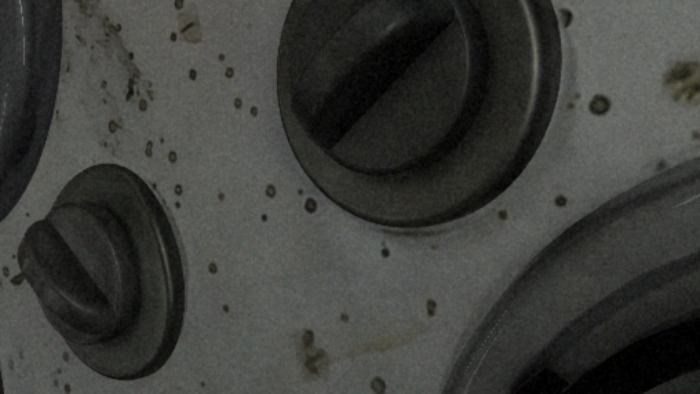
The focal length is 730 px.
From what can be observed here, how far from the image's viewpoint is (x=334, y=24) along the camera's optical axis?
122mm

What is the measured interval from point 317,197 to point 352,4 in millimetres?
39

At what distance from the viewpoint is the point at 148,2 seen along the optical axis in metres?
0.164

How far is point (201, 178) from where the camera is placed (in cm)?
15.9

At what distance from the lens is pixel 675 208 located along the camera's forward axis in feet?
0.313

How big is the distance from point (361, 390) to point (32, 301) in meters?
0.113

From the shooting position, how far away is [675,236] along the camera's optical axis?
0.313 ft

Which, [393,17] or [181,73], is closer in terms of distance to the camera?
[393,17]

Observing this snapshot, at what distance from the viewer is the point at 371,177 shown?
0.128m

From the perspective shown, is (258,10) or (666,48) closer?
(666,48)

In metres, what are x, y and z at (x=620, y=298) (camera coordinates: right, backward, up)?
(0.037, -0.103, -0.014)

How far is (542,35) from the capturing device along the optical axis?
0.359ft

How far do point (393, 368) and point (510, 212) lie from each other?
37mm

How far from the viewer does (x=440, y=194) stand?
12.1cm

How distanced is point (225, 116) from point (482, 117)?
6.1 centimetres

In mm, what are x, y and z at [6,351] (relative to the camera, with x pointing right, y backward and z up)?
(-105, -214, -47)

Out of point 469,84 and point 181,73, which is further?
point 181,73

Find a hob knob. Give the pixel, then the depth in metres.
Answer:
(386,104), 0.118 metres
